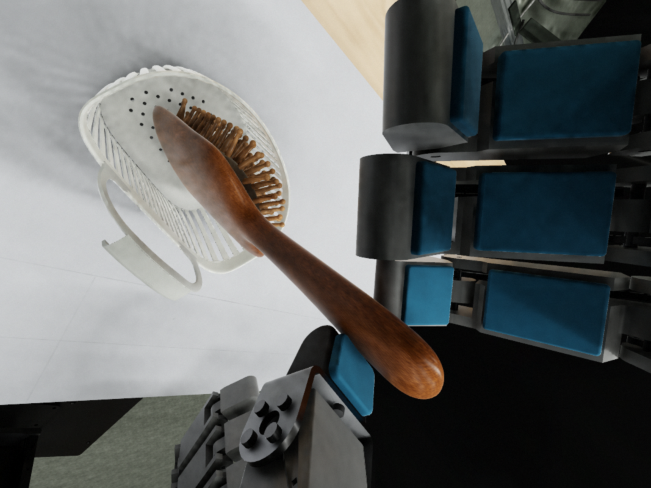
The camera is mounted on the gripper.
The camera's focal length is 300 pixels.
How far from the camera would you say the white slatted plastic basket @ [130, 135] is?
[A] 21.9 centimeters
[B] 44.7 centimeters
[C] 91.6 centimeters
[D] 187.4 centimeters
[A] 21.9 centimeters
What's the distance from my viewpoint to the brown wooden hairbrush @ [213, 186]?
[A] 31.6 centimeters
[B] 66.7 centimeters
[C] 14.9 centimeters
[C] 14.9 centimeters
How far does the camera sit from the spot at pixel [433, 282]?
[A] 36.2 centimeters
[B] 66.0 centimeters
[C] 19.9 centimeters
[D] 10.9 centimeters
[D] 10.9 centimeters
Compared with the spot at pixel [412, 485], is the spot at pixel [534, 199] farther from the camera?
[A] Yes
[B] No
[B] No
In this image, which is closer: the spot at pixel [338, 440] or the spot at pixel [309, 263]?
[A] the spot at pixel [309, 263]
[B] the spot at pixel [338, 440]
[B] the spot at pixel [338, 440]
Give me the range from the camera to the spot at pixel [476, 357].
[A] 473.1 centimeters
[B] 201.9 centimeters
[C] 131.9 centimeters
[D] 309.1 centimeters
[C] 131.9 centimeters
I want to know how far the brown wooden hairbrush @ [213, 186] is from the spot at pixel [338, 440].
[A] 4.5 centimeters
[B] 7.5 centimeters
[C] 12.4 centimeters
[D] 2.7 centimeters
[C] 12.4 centimeters
